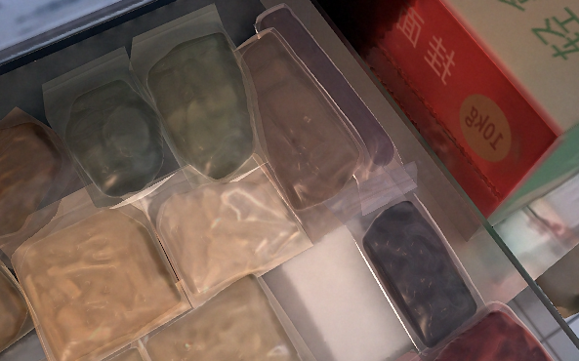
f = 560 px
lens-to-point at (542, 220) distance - 61.8 cm.
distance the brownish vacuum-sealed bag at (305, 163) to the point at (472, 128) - 15.2 cm.
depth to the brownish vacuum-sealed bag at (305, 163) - 48.6 cm.
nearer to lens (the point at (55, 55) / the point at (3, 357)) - The point at (3, 357).
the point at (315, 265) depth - 49.6 cm.
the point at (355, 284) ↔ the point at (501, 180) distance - 15.8 cm.
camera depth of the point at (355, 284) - 48.9 cm.
